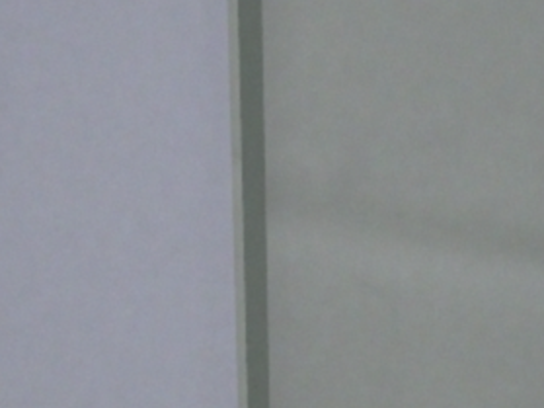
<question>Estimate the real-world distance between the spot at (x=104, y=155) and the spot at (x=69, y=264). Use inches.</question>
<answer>The spot at (x=104, y=155) and the spot at (x=69, y=264) are 0.7 inches apart.</answer>
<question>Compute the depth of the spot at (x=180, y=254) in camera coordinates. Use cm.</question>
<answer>The distance from the camera to the spot at (x=180, y=254) is 14.4 centimeters.</answer>
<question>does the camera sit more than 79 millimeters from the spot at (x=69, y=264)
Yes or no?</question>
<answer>yes</answer>
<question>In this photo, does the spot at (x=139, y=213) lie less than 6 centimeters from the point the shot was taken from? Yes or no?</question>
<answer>no</answer>
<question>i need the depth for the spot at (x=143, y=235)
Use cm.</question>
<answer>In camera coordinates, the spot at (x=143, y=235) has a depth of 14.1 centimeters.</answer>
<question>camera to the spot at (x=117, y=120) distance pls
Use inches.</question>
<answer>The spot at (x=117, y=120) is at a depth of 5.4 inches.</answer>
